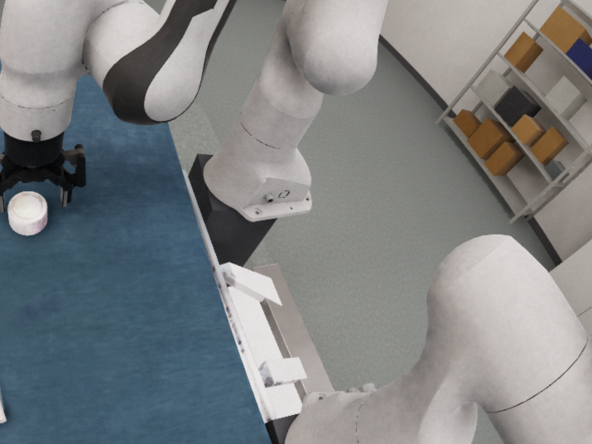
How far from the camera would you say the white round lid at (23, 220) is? 46.2 cm.
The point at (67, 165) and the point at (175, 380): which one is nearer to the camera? The point at (175, 380).
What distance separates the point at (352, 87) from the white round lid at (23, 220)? 46.8 cm.
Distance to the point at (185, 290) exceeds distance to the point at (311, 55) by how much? 10.9 cm.
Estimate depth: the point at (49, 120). 35.5 cm.
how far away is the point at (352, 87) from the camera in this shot 48.6 cm.
